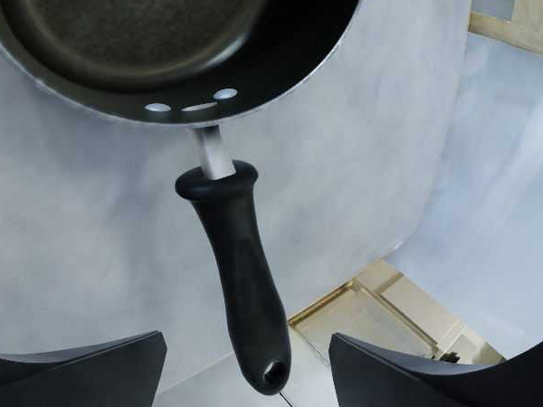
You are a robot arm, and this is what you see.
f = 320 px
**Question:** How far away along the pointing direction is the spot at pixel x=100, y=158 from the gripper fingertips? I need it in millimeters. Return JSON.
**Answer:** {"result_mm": 91}

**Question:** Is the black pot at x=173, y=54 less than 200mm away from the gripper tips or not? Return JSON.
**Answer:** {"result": true}

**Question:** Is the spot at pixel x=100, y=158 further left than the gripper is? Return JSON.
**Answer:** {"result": true}

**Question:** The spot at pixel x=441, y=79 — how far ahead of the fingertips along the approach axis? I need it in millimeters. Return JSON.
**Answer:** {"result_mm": 318}

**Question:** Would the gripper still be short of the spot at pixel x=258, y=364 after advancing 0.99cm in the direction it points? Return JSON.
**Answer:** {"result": true}

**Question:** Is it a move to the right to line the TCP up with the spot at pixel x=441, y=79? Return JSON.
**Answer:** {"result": true}

